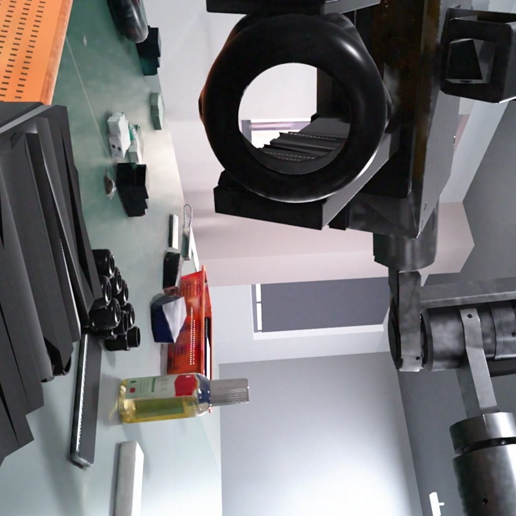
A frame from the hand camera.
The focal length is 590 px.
three-part TCP move to the spot at pixel <417, 280> - 4 inches right, 8 inches down, 13 inches forward
measured fingertip distance to the spot at pixel <405, 343> - 17 inches
fingertip-to-orange plastic basket at <38, 78> distance - 15 inches
